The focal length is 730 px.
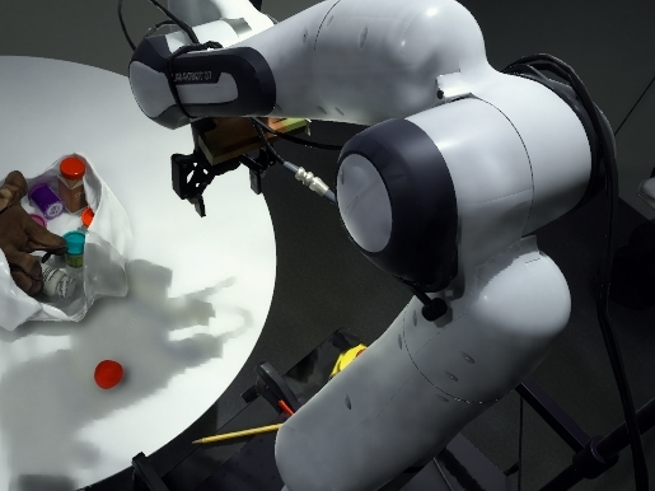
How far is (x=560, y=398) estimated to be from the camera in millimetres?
2230

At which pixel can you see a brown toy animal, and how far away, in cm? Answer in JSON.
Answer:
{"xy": [8, 228], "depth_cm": 123.0}

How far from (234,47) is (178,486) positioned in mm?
671

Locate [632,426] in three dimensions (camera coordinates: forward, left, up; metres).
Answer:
(0.527, -0.220, -0.130)

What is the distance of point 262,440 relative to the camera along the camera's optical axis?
1.106 meters

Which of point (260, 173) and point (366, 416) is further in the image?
point (260, 173)

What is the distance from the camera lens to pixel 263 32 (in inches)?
25.15

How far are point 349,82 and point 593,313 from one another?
2.125 meters

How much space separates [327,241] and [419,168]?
197.1cm

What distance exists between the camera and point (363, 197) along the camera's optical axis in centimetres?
47.6

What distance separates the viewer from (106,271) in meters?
1.282

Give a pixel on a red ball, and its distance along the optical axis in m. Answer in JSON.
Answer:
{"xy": [113, 374], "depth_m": 1.174}

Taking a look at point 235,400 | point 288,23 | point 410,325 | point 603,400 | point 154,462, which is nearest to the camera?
point 410,325

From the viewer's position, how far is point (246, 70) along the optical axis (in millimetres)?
629

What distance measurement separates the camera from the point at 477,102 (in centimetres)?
51.0

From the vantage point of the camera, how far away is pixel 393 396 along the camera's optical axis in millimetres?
623

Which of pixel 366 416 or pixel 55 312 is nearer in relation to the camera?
pixel 366 416

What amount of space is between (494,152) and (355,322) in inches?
70.81

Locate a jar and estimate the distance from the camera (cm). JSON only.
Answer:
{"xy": [74, 204], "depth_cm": 137.2}

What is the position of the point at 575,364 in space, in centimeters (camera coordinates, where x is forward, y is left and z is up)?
(231.9, -78.5, -37.7)
